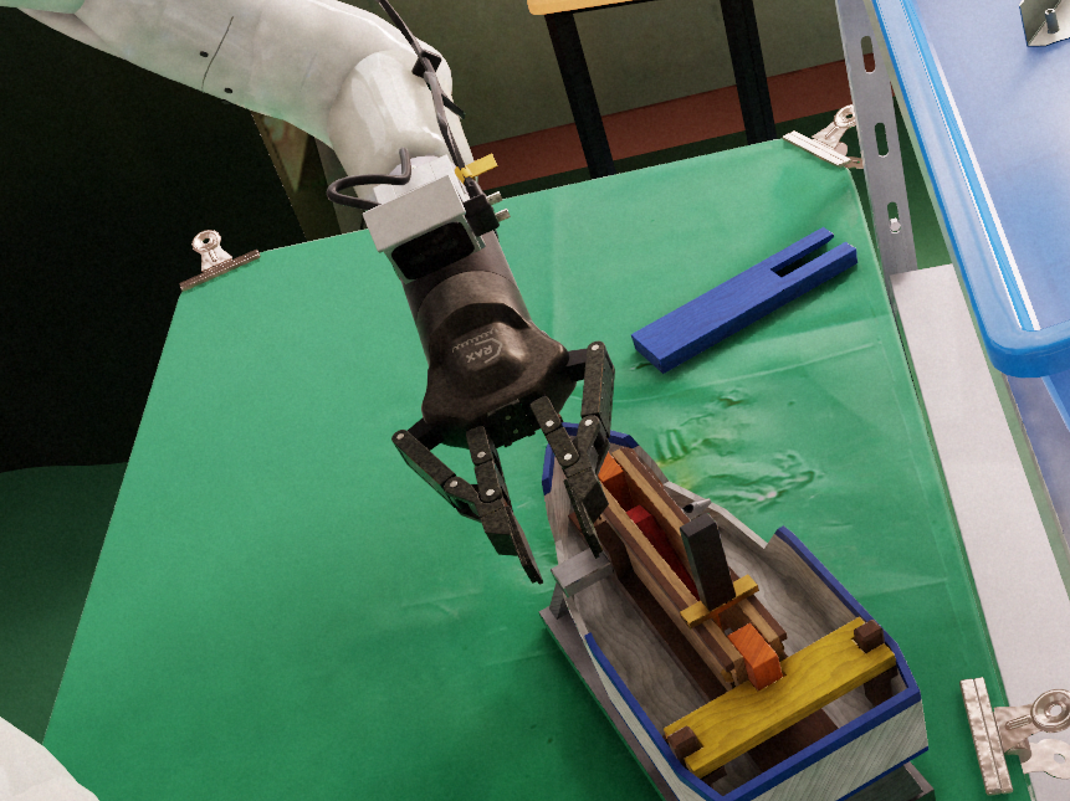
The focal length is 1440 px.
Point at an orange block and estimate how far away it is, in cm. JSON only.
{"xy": [761, 662], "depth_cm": 67.9}
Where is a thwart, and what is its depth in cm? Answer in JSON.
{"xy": [839, 673], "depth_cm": 68.4}
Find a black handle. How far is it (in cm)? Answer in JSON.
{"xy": [700, 543], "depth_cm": 67.0}
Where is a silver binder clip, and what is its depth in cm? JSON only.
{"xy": [999, 728], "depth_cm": 77.5}
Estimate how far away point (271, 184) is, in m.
1.99
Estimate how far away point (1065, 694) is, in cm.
76.4
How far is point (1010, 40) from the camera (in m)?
0.73
